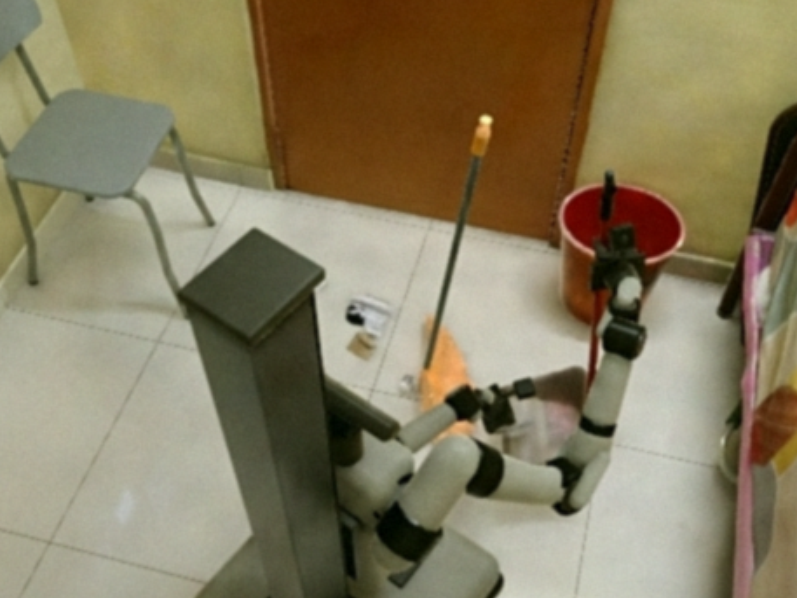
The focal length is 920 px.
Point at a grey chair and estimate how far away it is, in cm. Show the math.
Pixel: (107, 129)
Opposite edges: (7, 185), (174, 114)
Size in the image = √((174 - 7)² + (185 - 114)²) = 181 px
Actual size ≈ 45.2 cm
Distance = focal length · actual size / size in the image = 920 · 45.2 / 181 = 229.7 cm
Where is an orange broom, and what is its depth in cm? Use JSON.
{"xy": [442, 351], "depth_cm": 245.5}
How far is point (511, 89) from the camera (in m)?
2.33
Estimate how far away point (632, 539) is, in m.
2.16
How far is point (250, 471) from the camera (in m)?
1.26
